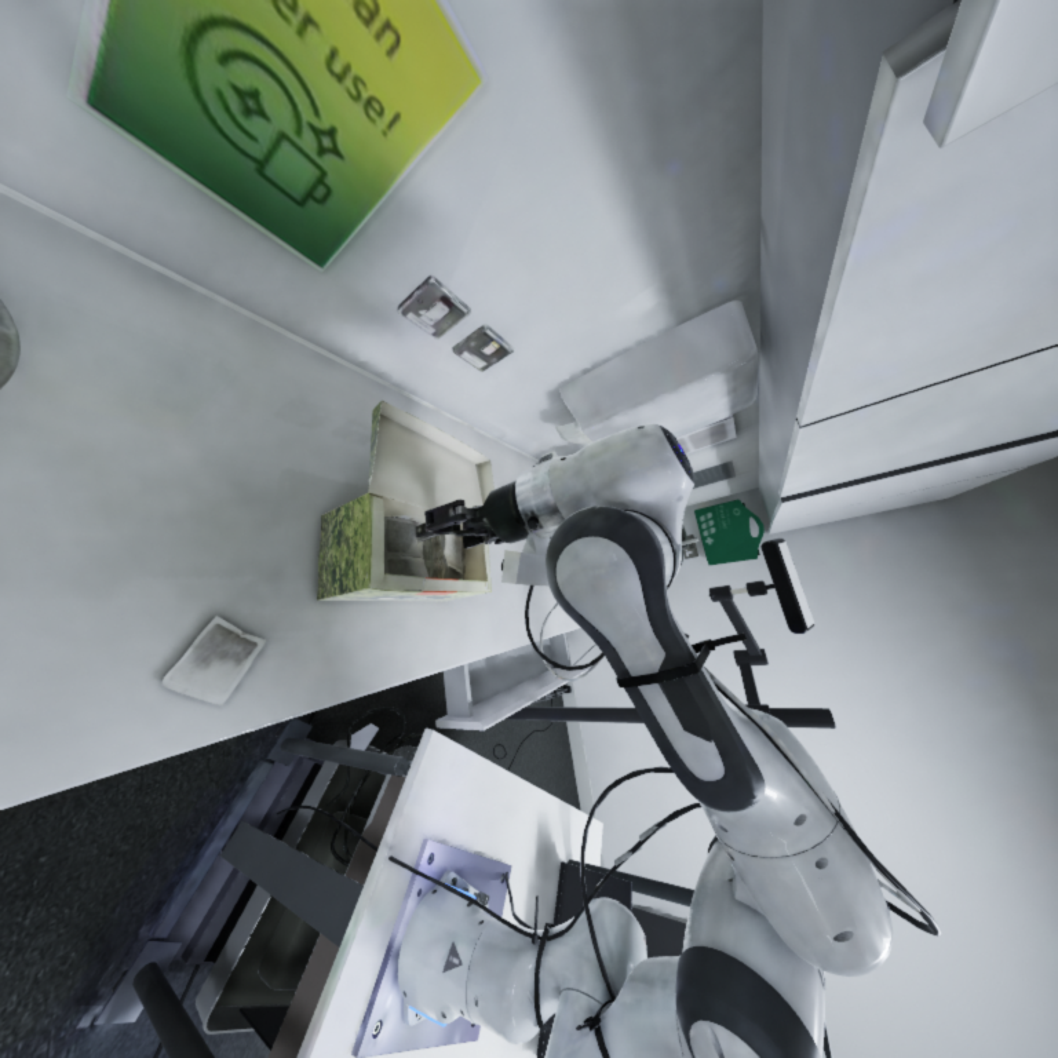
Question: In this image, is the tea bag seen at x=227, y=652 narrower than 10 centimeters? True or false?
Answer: true

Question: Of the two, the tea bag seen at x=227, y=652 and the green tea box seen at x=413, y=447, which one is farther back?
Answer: Farther: the green tea box

